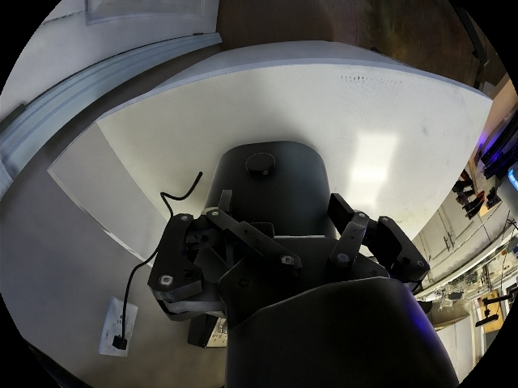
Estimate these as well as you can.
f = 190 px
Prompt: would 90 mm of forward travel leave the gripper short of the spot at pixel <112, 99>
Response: yes

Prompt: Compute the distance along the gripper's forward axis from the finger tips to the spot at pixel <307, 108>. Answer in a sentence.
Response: In the pointing direction, the distance still to close between the jaws and the spot at pixel <307, 108> is 55 mm.

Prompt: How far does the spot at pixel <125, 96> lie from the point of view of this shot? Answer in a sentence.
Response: From the look of it, the spot at pixel <125, 96> is 298 mm from the camera.

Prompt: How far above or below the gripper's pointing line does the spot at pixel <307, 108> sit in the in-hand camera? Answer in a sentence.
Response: In the eye-in-hand camera, the up/down gap between the gripper's aim and the spot at pixel <307, 108> is 78 mm up.

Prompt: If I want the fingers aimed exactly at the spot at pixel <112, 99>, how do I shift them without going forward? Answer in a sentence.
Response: To line the gripper up with the spot at pixel <112, 99>, it should move 301 mm to the left and 129 mm up.

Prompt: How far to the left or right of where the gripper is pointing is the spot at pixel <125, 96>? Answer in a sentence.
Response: Compared with the fingertips, the spot at pixel <125, 96> sits off to the side by 294 mm to the left.

